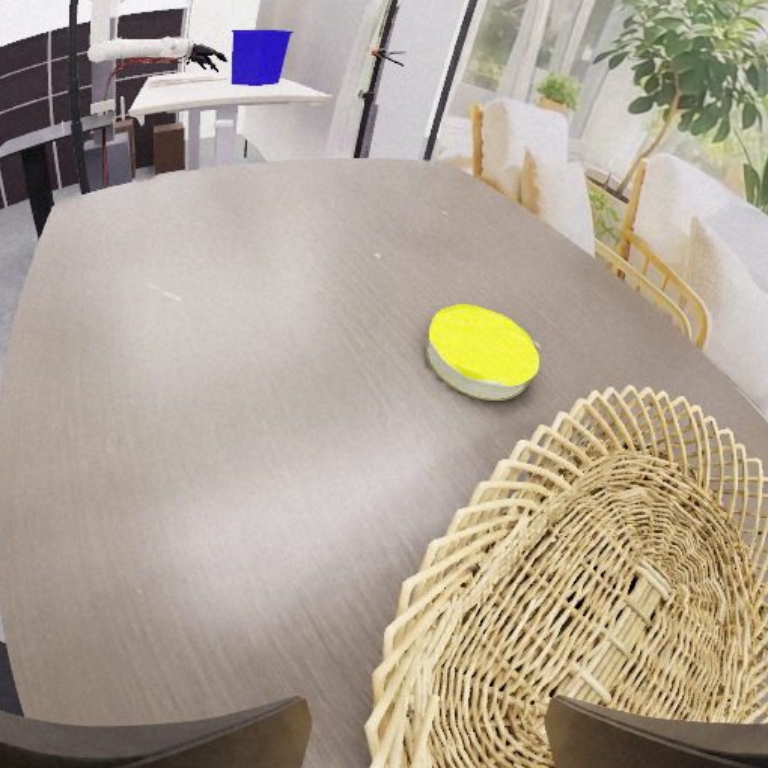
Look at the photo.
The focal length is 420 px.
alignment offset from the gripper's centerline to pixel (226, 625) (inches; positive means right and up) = -3.7, -1.7
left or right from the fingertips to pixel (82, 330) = left
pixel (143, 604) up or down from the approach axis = down
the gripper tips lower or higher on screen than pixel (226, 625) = lower
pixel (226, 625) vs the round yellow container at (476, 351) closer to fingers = pixel (226, 625)
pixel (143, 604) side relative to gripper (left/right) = left
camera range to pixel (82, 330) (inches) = 9.7
